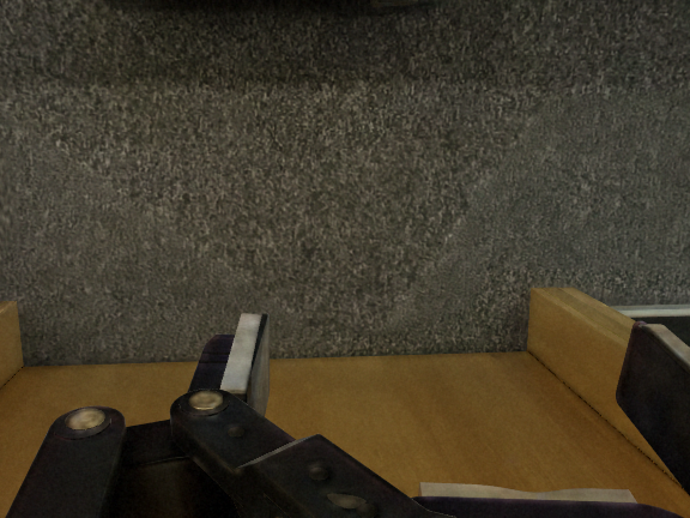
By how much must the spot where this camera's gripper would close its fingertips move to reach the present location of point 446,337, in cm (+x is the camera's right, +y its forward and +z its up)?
(15.9, 101.4, -12.3)

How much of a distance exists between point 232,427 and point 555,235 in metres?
1.135

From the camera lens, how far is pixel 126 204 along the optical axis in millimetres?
1068

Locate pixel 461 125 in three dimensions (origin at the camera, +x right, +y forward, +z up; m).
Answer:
(0.197, 1.105, 0.227)

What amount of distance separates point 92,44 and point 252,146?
0.297 meters

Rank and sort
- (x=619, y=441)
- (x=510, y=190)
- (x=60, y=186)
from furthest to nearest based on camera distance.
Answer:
(x=510, y=190), (x=60, y=186), (x=619, y=441)

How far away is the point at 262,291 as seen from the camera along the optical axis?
3.692 feet

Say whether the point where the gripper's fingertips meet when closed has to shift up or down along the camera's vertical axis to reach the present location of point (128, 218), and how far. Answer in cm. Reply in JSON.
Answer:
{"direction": "up", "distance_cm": 8.7}

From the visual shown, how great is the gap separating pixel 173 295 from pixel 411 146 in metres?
0.483

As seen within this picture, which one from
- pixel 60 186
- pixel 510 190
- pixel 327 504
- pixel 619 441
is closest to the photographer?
pixel 327 504

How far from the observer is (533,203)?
1148 millimetres

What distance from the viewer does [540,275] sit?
117.7 centimetres

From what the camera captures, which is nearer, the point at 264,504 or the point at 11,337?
the point at 264,504

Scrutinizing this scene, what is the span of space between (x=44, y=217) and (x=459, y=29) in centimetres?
75.5

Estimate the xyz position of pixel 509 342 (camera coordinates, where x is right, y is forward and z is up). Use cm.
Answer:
(30.1, 119.7, -15.2)

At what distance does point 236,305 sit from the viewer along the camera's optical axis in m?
1.125

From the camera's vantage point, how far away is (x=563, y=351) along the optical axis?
105.4 centimetres

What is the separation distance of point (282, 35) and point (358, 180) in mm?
267

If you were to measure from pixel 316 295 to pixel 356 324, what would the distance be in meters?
0.089

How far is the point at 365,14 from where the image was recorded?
3.445ft

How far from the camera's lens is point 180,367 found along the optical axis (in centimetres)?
110.4

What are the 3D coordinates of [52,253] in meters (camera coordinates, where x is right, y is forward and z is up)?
(-0.495, 1.070, 0.009)

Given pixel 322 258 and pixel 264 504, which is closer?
pixel 264 504

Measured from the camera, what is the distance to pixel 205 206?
1084 millimetres

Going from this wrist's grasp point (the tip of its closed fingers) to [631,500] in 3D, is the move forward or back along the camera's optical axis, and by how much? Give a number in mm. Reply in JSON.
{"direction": "back", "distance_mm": 74}

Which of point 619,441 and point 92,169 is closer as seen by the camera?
point 619,441

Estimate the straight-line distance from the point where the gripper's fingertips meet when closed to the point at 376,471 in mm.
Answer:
658
